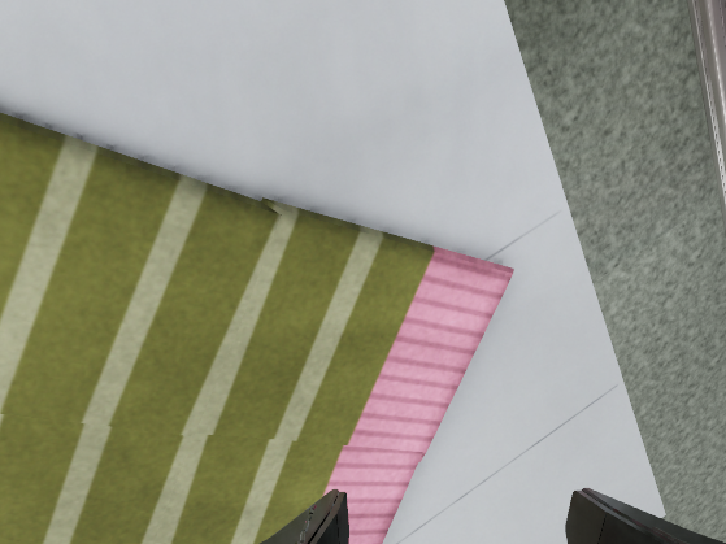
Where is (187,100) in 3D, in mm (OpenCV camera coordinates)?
(-41, -40, 160)

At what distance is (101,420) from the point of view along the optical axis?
0.598 feet

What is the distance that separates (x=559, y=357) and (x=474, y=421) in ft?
0.128

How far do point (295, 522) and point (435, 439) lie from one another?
5.98 inches

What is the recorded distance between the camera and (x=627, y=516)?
0.094 m

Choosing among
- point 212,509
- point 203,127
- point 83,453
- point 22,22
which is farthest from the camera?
point 212,509

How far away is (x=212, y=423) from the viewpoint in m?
0.195

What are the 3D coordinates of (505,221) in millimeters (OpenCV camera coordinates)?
(45, -16, 209)

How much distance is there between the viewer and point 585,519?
4.35 inches

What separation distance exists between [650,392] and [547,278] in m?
1.210

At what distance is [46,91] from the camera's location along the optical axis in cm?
14.9

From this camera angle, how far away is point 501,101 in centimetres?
19.0

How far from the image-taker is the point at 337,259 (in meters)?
0.187

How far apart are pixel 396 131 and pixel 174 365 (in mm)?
87

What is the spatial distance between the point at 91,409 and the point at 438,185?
0.366 feet

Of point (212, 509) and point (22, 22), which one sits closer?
point (22, 22)

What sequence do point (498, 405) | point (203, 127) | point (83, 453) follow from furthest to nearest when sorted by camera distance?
point (498, 405) → point (83, 453) → point (203, 127)

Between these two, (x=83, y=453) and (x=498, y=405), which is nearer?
(x=83, y=453)

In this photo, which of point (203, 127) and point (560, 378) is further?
point (560, 378)

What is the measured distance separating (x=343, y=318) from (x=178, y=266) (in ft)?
0.163

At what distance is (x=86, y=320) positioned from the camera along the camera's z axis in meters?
0.169

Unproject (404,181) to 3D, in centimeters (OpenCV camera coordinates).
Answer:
(1.2, -2.6, 19.0)

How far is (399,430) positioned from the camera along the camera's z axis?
0.734 feet
